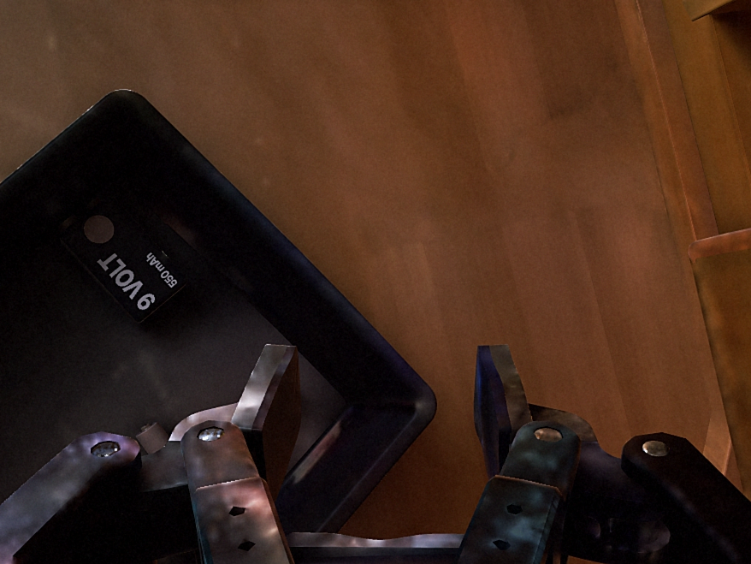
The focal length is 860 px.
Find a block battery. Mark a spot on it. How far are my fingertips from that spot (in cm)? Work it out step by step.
Where the fingertips would meet: pixel (387, 378), depth ≈ 20.8 cm
Block battery: pixel (133, 257), depth ≈ 33.6 cm
Forward = object depth - fingertip depth = 33.6 - 20.8 = 12.8 cm
Right of the fingertips ≈ -10.2 cm
Down from the fingertips ≈ -4.0 cm
Total distance = sqrt(forward^2 + right^2 + down^2) = sqrt(12.8^2 + (-10.2)^2 + (-4.0)^2) = 16.8 cm
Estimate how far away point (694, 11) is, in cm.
26.9
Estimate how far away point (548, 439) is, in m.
0.16
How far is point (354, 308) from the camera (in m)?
0.34
